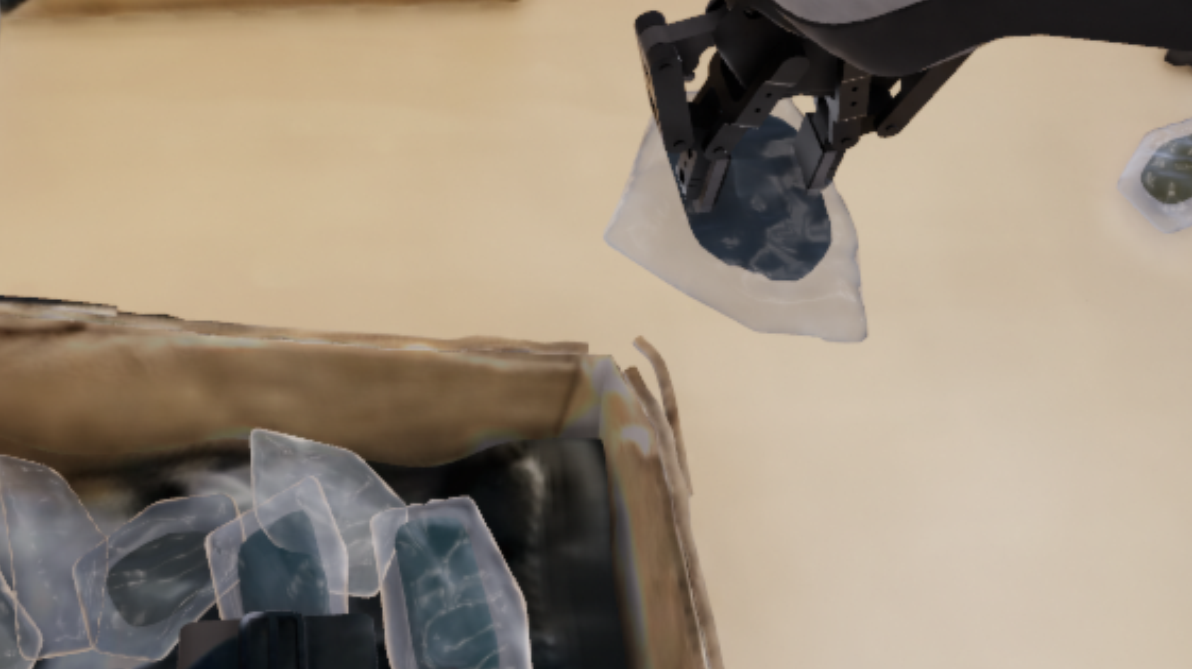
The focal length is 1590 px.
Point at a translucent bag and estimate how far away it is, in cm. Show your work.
Pixel: (432, 629)
Edge pixels: (384, 634), (526, 619)
Apparent span = √((526 - 384)² + (634 - 619)²) = 143 px
Real span ≈ 5.9 cm
Distance from the camera = focal length · real span / apparent span = 1590 · 5.9 / 143 = 65.6 cm
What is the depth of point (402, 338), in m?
0.687
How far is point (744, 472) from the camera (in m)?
0.869
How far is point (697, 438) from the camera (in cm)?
87.9
